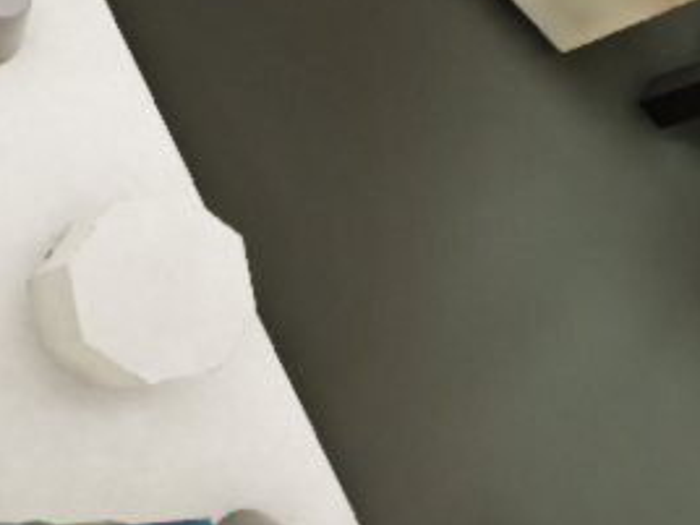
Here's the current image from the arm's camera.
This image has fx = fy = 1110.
how much deeper in the frame is the spot at (246, 144) than the spot at (197, 228)
2.3 in.
Next, the distance between the spot at (97, 280) and the spot at (374, 171).
4.6 in.
What's the camera depth reading for the spot at (374, 171)?
13.5 in.
What's the z-distance of the spot at (58, 165) from the camera?
11.2 in.
depth from camera for the spot at (124, 270)
9.9 in.
Find the depth of the spot at (131, 346).
9.9 in.
